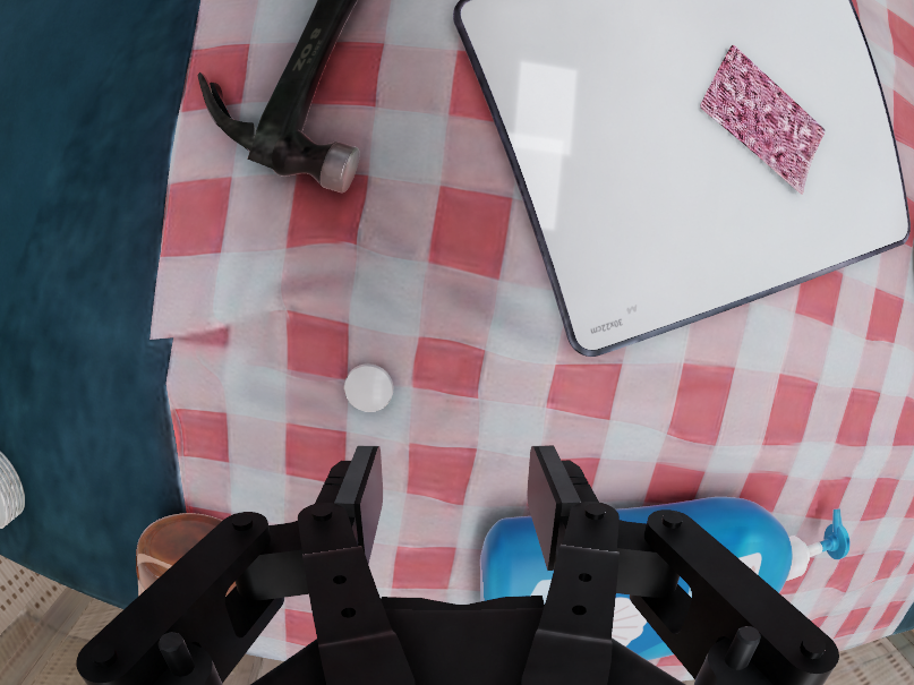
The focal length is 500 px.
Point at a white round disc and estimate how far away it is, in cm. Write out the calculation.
Pixel: (364, 391)
Edges: (344, 387), (393, 387)
Size in pixels = 393 - 344 = 49 px
True size: about 2.9 cm
Depth = focal length * true size / size in pixels = 500 * 2.9 / 49 = 29.6 cm
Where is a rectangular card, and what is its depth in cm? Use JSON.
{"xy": [754, 108], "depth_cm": 24.1}
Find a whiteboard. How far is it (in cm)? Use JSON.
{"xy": [615, 198], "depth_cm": 26.2}
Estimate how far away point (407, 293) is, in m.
0.283
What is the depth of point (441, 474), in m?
0.315
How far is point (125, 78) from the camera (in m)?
0.241
